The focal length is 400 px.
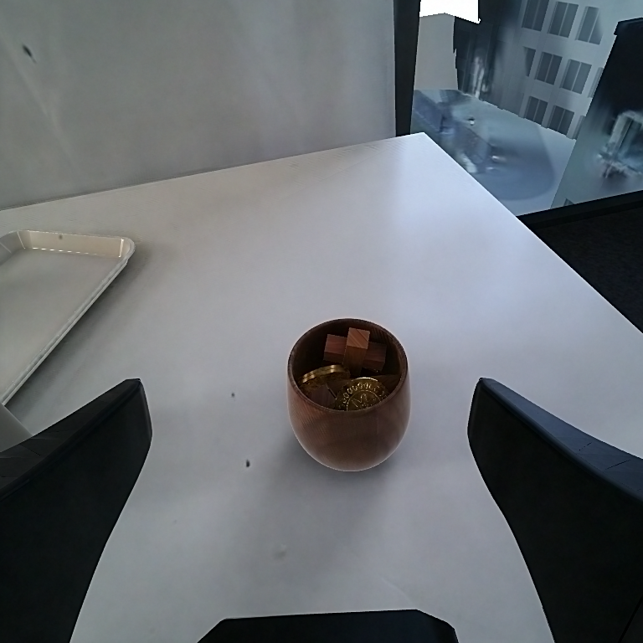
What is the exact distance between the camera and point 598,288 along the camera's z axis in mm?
1360

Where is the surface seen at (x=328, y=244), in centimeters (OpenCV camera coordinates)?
(0.8, -8.3, 42.8)

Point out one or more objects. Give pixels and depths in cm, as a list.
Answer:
- reddish-brown wooden block (334, 344): 23.6 cm

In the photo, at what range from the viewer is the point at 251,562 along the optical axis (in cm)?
22.8

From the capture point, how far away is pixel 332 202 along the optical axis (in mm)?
485

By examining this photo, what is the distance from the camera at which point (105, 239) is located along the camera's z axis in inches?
17.10

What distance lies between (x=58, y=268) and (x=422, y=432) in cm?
40.7

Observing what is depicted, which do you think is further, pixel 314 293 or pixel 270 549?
pixel 314 293

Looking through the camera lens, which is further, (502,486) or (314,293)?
(314,293)

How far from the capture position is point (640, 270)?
140.3 cm

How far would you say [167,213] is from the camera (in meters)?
0.496

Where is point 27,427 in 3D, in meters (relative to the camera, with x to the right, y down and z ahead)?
(-0.221, 0.079, 0.301)

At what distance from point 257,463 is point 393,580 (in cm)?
10.7

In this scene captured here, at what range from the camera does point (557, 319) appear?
333 millimetres

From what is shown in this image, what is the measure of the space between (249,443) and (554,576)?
21.8cm

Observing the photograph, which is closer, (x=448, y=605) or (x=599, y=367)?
(x=448, y=605)

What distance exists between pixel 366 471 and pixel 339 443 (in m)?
0.058

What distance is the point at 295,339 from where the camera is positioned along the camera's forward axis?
1.115 ft
